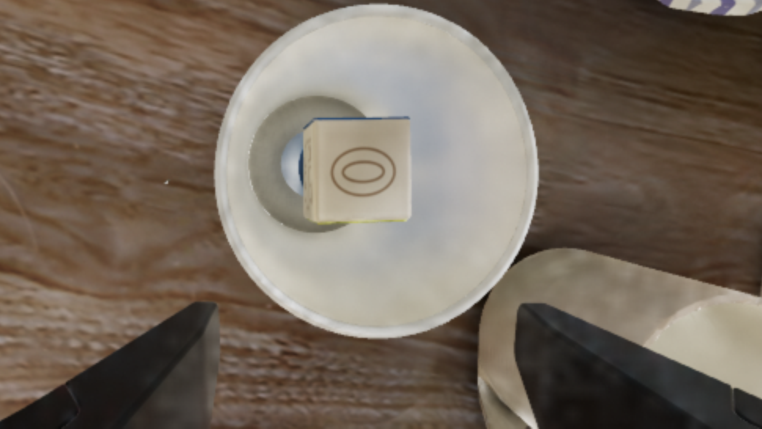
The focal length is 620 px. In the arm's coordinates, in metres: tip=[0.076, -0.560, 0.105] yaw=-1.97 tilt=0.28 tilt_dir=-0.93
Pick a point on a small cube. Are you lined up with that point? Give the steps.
Small cube: at (348, 159)
Spot straight below the gripper: (278, 228)
Gap right in the image: about 0.013 m
Gap up in the image: about 0.028 m
Image right, in the arm's axes = (cos(yaw), sin(yaw)) = (cos(-1.97), sin(-1.97)) = (-0.389, -0.921)
Image up, in the arm's axes = (-sin(yaw), cos(yaw)) = (0.921, -0.389)
Move = gap right * image right + gap up * image up = 0.013 * (-0.389, -0.921) + 0.028 * (0.921, -0.389) = (0.021, -0.023) m
Goal = tip + move = (0.076, -0.560) + (0.021, -0.023) = (0.097, -0.583) m
Length of the move = sqrt(0.021^2 + (-0.023)^2) = 0.031 m
Lined up (within 0.02 m)? 0.031 >= 0.02, so no
